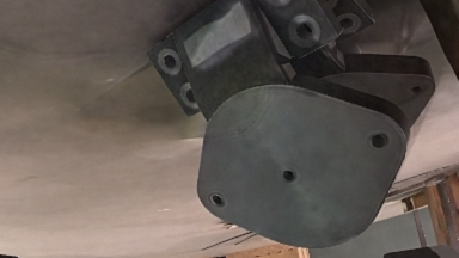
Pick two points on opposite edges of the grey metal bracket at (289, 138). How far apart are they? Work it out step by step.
True span ≈ 19.5 cm
Edge pixels: (203, 10), (356, 236)
Apparent span = √((356 − 203)² + (236 − 10)²) = 273 px
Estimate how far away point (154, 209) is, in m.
1.17
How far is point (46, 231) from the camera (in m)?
1.28
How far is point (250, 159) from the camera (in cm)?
31.5
